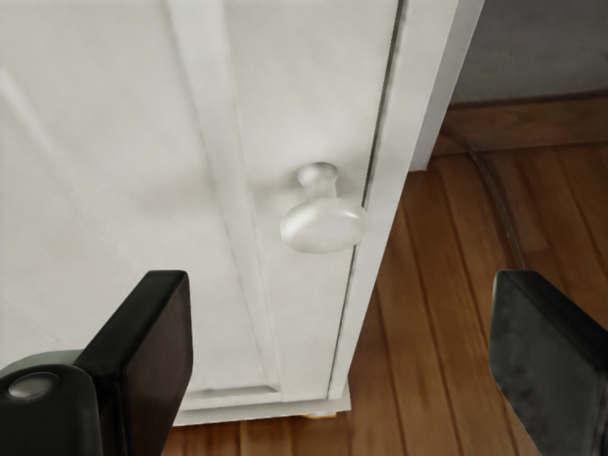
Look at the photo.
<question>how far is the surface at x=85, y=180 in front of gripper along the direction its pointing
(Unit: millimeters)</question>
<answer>79 mm</answer>
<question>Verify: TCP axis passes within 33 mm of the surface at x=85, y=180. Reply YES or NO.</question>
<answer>NO</answer>
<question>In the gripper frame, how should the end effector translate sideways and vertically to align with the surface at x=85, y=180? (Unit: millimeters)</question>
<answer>81 mm left, then 10 mm up</answer>
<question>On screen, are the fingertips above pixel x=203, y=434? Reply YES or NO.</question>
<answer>YES</answer>
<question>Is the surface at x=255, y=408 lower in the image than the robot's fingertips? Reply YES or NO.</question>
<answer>YES</answer>
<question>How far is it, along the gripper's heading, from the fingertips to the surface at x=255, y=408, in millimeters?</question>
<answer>332 mm</answer>
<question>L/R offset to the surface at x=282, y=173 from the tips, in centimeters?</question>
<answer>1.4 cm left</answer>
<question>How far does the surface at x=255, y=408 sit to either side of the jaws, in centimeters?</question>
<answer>5.2 cm left</answer>
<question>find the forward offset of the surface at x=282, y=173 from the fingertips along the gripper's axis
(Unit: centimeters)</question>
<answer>7.3 cm</answer>
